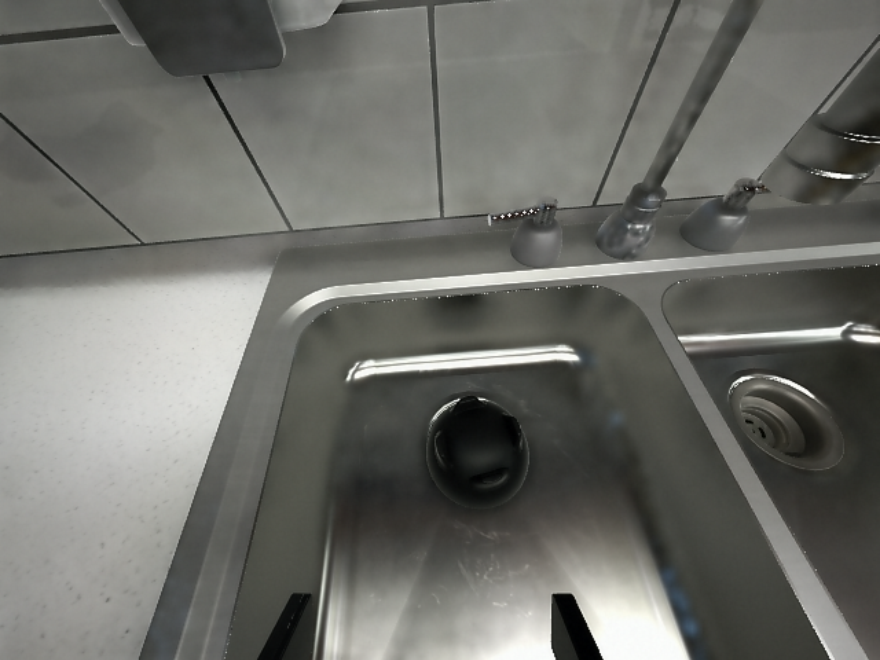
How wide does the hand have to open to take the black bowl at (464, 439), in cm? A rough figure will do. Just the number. 11
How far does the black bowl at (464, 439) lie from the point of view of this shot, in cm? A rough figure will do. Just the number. 32
